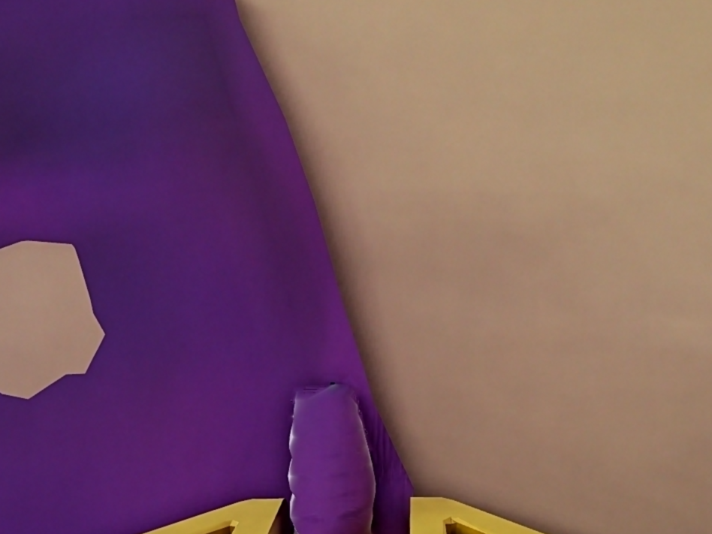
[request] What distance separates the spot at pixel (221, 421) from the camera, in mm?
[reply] I'd say 87 mm.
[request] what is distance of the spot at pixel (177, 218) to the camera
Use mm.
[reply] It's roughly 88 mm from the lens.
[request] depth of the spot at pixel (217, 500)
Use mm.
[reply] Looks like 87 mm.
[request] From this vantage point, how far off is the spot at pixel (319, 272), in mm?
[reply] That's 84 mm.
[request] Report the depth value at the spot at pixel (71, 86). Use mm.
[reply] The depth is 92 mm.
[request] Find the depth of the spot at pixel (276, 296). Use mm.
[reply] Its depth is about 87 mm.
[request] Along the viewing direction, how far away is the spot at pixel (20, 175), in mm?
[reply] It's about 90 mm away.
